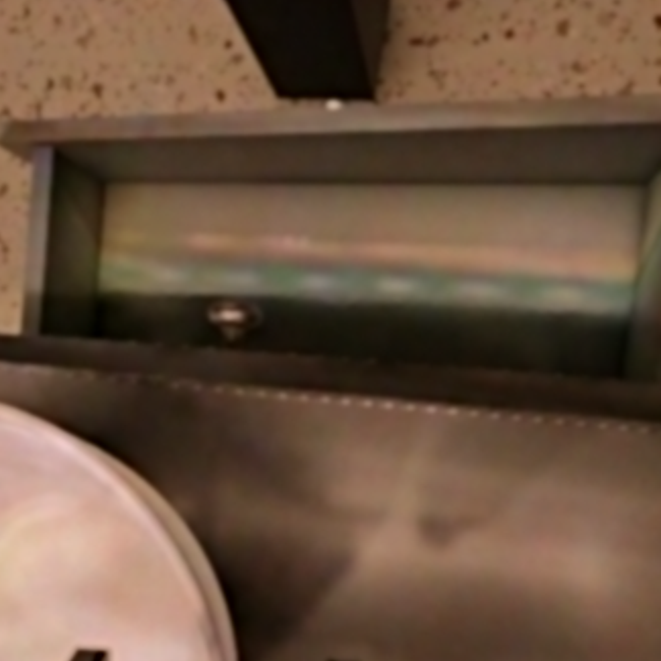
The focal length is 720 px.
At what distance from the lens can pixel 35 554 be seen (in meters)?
0.187

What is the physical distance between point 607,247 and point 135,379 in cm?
51.5

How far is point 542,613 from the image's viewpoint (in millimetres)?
177

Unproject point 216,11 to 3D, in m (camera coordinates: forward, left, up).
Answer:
(1.140, 0.177, 0.460)

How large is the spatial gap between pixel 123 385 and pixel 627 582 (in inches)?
5.42

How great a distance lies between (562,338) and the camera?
24.73 inches

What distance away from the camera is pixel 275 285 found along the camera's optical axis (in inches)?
26.37

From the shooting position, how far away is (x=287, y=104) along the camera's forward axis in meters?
1.106

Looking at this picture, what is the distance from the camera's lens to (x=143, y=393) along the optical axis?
19.9cm

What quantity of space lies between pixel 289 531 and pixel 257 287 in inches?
19.53

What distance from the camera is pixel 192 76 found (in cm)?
113.5

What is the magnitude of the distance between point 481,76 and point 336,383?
862 millimetres

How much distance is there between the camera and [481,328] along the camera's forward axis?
639mm

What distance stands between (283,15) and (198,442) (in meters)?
0.776

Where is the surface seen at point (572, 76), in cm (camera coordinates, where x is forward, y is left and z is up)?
(105.1, -29.7, 31.2)

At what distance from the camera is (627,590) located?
0.574 feet

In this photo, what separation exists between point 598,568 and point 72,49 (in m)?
1.208

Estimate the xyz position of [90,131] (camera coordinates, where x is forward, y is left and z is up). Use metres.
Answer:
(0.587, 0.194, 0.156)
